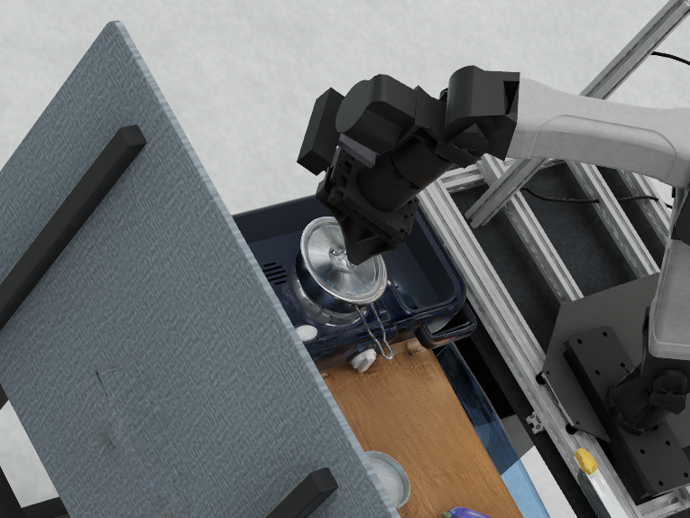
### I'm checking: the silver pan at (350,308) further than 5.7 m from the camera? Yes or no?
No.

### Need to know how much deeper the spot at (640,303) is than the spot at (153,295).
0.5 m.

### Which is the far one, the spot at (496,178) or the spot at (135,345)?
The spot at (496,178).

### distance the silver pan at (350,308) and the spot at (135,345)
0.3 m.

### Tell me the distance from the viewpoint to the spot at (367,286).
2.9 m.

